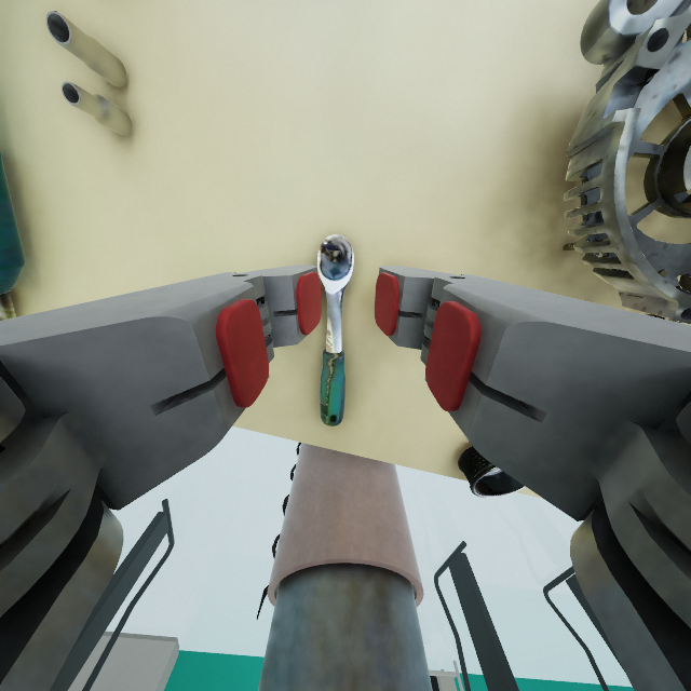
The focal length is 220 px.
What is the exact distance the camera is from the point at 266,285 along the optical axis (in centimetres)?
9.5

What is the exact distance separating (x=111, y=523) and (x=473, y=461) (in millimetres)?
248

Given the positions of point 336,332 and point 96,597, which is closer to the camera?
point 96,597

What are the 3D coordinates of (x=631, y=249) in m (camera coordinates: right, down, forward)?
(0.124, -0.041, 0.094)

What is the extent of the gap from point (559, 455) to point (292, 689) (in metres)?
0.24

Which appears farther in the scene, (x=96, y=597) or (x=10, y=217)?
(x=10, y=217)

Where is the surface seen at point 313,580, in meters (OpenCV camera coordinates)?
(-0.027, 0.201, 0.186)

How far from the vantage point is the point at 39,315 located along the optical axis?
0.04m

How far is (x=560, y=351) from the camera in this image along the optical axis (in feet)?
0.12

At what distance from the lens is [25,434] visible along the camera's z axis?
0.101 ft

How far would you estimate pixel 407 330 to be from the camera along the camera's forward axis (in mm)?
105

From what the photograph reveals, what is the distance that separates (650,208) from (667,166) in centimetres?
1.8

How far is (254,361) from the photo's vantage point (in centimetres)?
6.7

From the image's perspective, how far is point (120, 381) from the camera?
0.04m

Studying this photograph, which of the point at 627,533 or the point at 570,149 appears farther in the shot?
the point at 570,149

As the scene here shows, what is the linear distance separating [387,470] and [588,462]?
0.28 meters

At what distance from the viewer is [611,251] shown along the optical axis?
102mm
